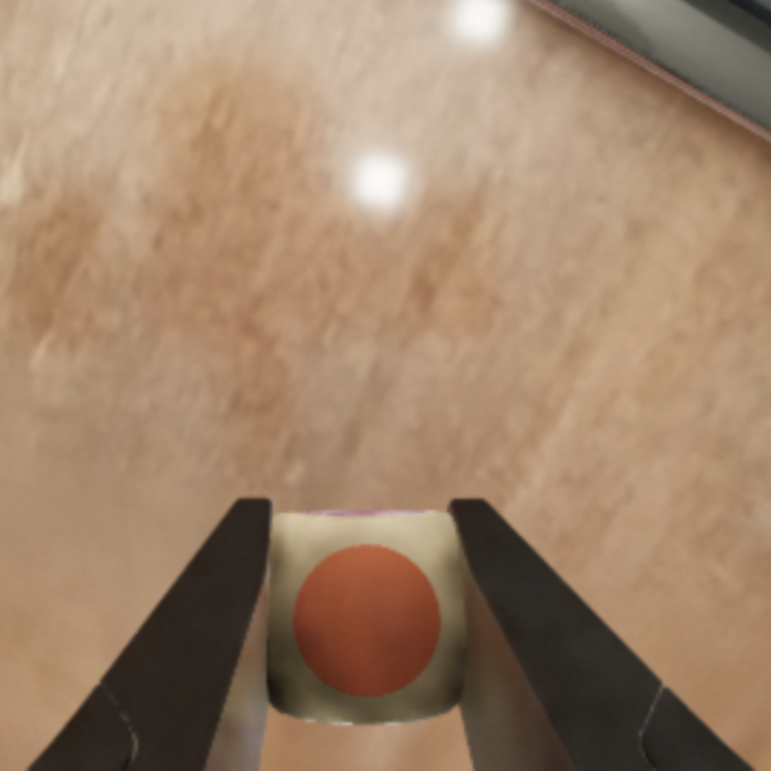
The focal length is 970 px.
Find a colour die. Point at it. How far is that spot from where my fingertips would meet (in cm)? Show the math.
Where the fingertips would meet: pixel (343, 533), depth ≈ 11.4 cm
Colour die: pixel (345, 631), depth ≈ 9.8 cm
Forward = object depth − fingertip depth = 9.8 − 11.4 = -1.6 cm
Right of the fingertips ≈ 0.0 cm
Down from the fingertips ≈ 0.7 cm
Straight-line distance = √(forward² + right² + down²) = √((-1.6)² + 0.0² + 0.7²) = 1.7 cm
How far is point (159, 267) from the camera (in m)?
0.20
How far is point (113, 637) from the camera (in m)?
0.22
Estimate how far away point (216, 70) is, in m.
0.19
